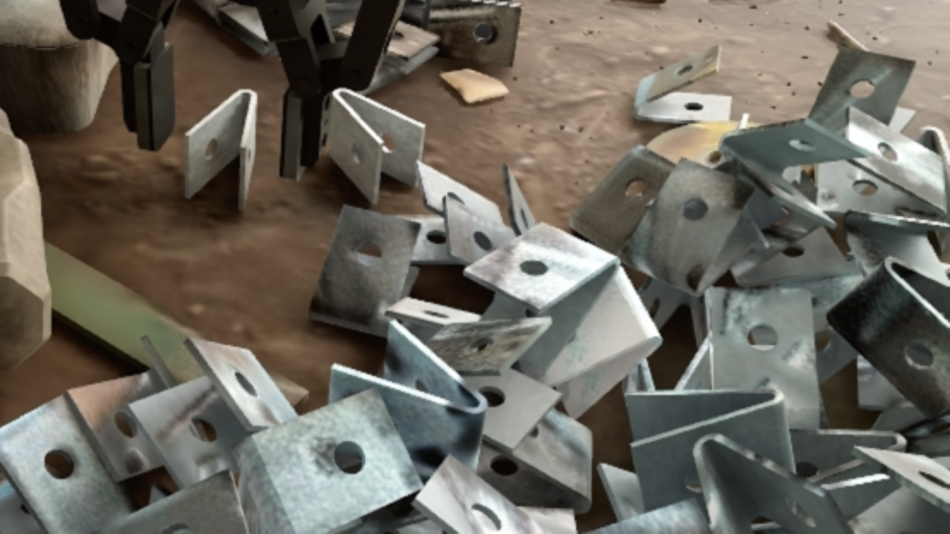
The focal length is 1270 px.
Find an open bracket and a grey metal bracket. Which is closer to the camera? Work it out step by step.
Open bracket: at (506, 419), depth: about 36.6 cm
Grey metal bracket: at (222, 129), depth: about 50.0 cm
Depths: 36.6 < 50.0
Closer to the camera: open bracket
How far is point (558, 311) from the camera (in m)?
0.395
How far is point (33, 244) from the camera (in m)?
0.392
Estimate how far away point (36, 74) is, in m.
0.505
